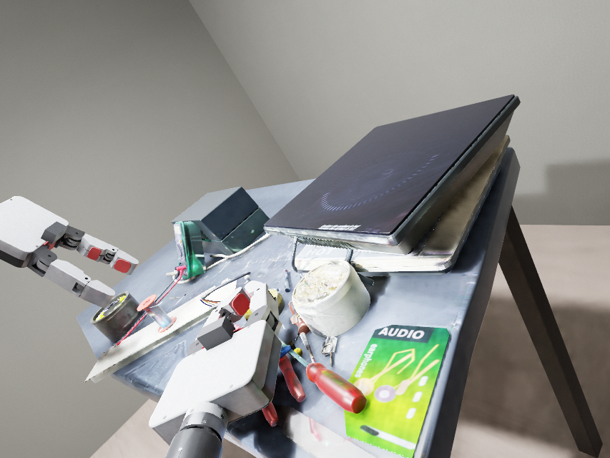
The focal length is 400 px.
Along the optical axis, what's the offset from the cream cylinder at x=334, y=283 to the white casing at x=197, y=309?
Answer: approx. 0.273 meters
How far is the spot at x=515, y=79 from where the picture was taken?
Answer: approx. 1.455 meters
what depth is the red handled screwdriver at x=352, y=402 at
Answer: approx. 0.410 meters
Between the red handled screwdriver at x=352, y=402 and the spot at x=515, y=79, how far is it?
Answer: approx. 1.479 meters
Give me the range from the camera to the black induction cooktop at x=357, y=206.
Answer: approx. 0.550 meters
From the camera, how far is the spot at x=23, y=178?
Answer: approx. 2.032 meters
